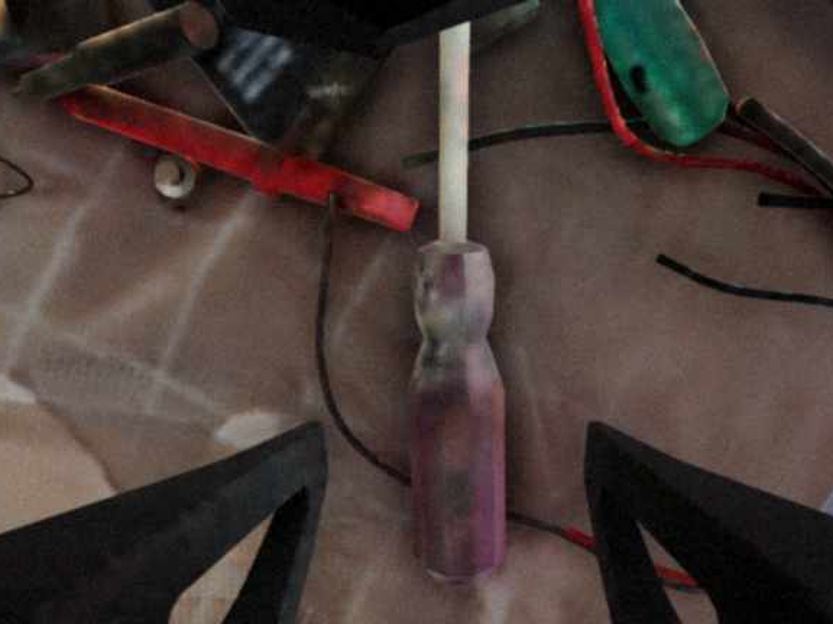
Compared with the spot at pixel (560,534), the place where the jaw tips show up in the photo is higher.
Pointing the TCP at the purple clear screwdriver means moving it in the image up.
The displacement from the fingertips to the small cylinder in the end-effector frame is 3 inches left, 2 inches up and 1 inch forward.
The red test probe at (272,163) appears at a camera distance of 5 inches.
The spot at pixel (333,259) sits 2 inches from the gripper's fingertips.
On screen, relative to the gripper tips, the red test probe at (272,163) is higher.
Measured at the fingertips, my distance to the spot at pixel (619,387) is 2 inches.
